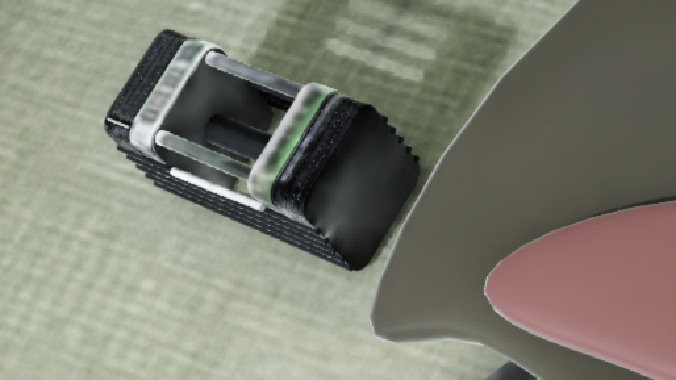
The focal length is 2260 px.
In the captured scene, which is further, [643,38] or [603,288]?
[643,38]

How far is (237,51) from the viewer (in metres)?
2.676

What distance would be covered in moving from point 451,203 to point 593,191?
0.493 ft

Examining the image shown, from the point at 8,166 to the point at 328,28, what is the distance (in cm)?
43.2

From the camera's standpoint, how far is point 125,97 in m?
2.488

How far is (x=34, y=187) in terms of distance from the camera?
8.877 ft

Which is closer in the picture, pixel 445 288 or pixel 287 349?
pixel 445 288

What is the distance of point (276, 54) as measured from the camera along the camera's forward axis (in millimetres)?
2649

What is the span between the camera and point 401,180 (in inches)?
96.44

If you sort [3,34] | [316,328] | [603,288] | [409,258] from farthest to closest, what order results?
1. [3,34]
2. [316,328]
3. [409,258]
4. [603,288]

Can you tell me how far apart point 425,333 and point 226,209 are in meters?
0.385

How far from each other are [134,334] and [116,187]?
0.203 metres

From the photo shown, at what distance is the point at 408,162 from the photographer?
96.40 inches

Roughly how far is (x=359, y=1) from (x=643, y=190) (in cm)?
59.2

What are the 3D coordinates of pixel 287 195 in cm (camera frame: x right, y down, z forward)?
(-5.2, 0.5, 233.6)

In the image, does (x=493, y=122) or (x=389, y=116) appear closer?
(x=493, y=122)

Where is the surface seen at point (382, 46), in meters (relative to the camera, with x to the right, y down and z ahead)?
(0.051, -0.164, 2.589)

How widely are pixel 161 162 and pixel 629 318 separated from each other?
0.639m

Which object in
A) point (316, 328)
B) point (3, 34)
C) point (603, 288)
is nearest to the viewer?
point (603, 288)

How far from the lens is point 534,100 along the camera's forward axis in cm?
225.9

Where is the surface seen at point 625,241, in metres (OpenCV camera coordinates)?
(0.268, 0.048, 2.106)

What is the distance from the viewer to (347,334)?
242.2cm

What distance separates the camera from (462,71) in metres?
2.525
